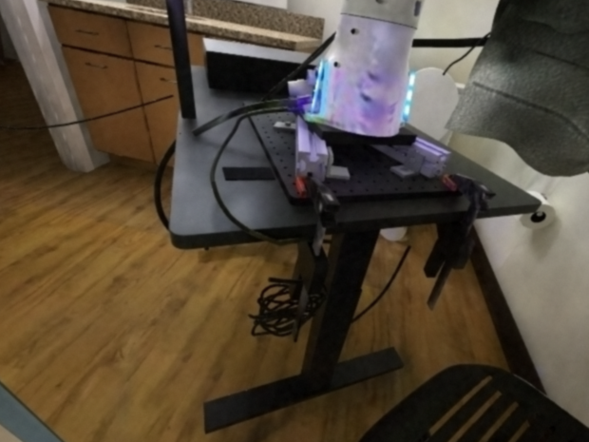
1. closer one? the surface at 204,441 / the loose cord @ 270,110
Reply in plain English.
The loose cord @ 270,110, by the look of it.
2. In terms of distance to the camera, which is greater: the surface at 132,57 or the surface at 247,94? Reply in plain English.
The surface at 132,57 is further.
3. I want the one farther from the camera, the surface at 12,414 or the surface at 137,251. Reply in plain English.
I'd go with the surface at 137,251.
4. Range to the surface at 396,263? Use millimetres. Reply in plain English.
It's roughly 1412 mm from the lens.
